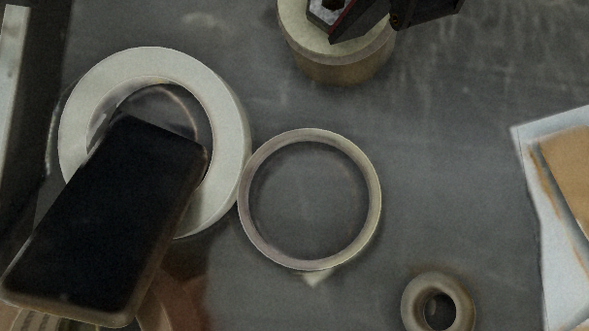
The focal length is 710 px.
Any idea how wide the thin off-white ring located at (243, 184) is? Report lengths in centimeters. approx. 9.2 cm
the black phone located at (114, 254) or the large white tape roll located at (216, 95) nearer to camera the black phone
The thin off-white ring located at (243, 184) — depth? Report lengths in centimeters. approx. 46.1 cm
